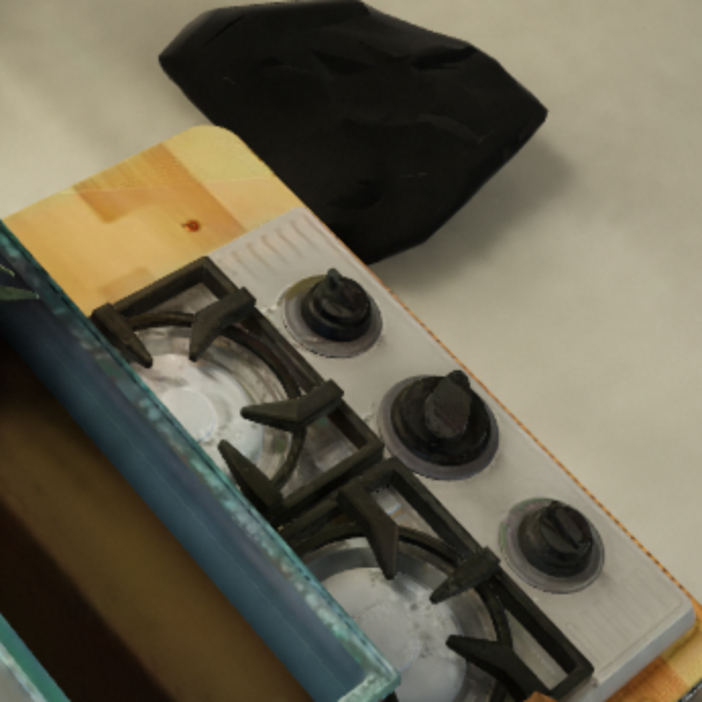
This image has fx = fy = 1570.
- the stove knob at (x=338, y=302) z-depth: 772 mm
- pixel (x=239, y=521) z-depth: 531 mm
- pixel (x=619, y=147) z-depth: 1776 mm
